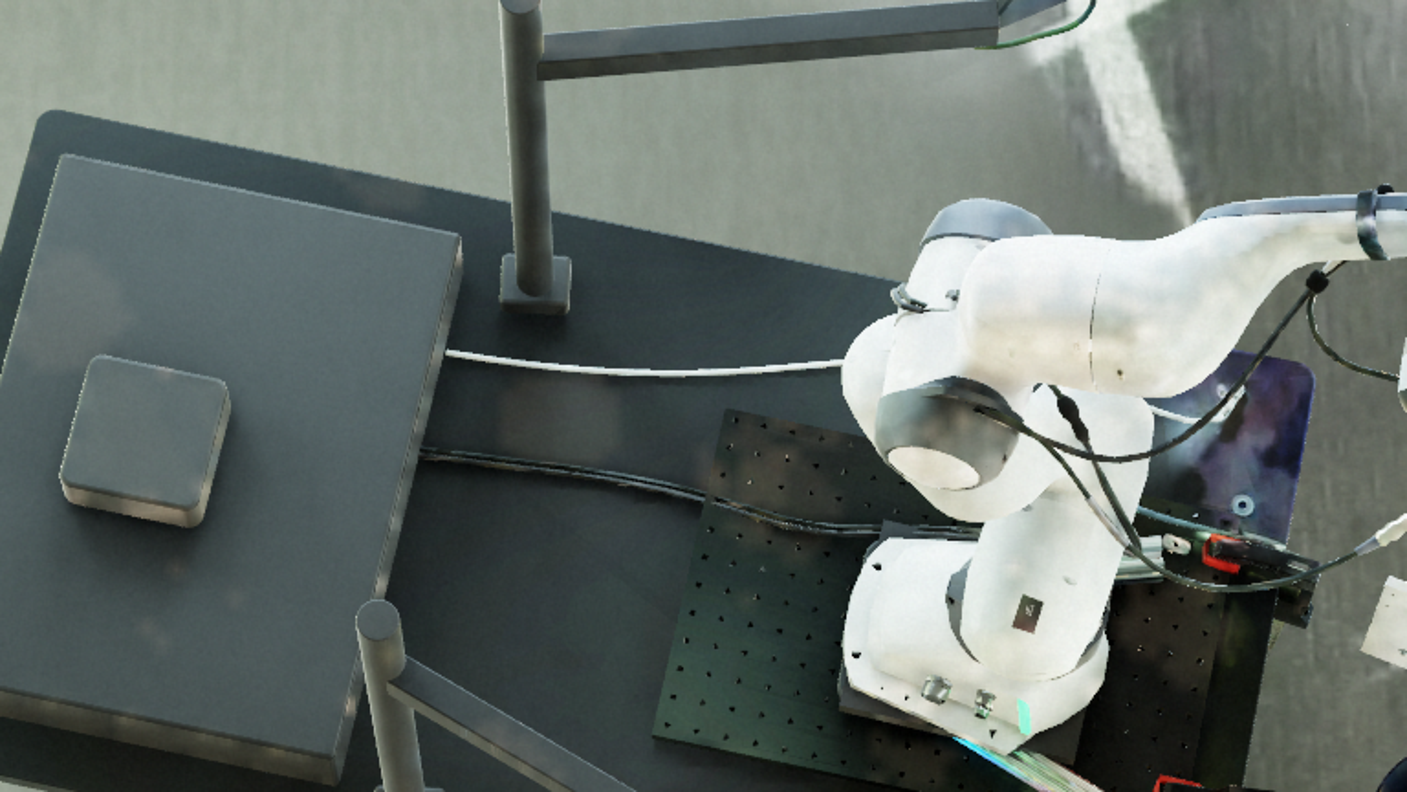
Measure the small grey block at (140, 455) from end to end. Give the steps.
Physical span ≈ 12.8 cm
Edges: (126, 515), (163, 366)
Span in the image = √((163 - 126)² + (515 - 366)²) = 154 px
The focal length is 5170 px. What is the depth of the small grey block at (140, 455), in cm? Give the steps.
Distance from the camera = focal length · physical span / span in the image = 5170 · 12.8 / 154 = 429.7 cm
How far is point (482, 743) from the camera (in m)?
3.93
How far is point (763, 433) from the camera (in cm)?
447.3
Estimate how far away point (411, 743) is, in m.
4.11
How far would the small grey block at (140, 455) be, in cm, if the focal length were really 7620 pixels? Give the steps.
Distance from the camera = focal length · physical span / span in the image = 7620 · 12.8 / 154 = 633.4 cm
